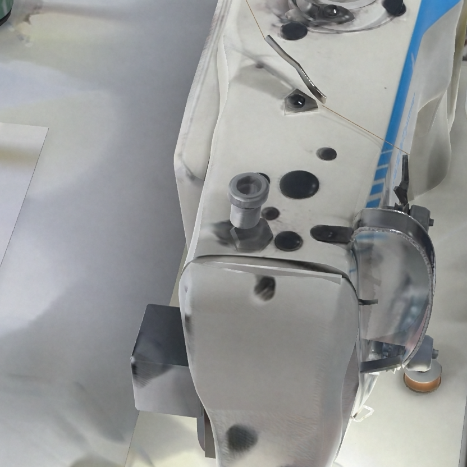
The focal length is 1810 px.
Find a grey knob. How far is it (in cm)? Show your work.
Pixel: (242, 186)
Endpoints: (248, 172), (248, 228)
Size in pixels = 228 - 172 = 56 px
Physical size ~ 2.4 cm
Depth = focal length * physical size / size in pixels = 1810 * 2.4 / 56 = 77.6 cm
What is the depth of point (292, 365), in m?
0.779
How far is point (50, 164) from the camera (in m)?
1.117
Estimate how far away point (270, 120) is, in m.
0.814
